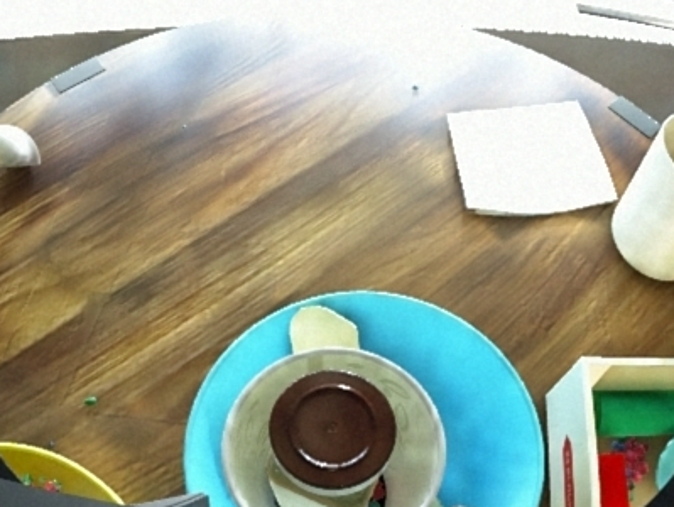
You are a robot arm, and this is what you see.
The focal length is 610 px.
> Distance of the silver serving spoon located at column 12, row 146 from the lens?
Around 16.2 inches
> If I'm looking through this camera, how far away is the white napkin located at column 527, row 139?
Around 19.0 inches
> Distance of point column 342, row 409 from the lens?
Around 8.2 inches
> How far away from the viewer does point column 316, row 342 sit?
Around 13.1 inches
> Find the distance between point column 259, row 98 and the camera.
Around 20.0 inches
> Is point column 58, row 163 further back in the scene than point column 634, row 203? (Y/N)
Y
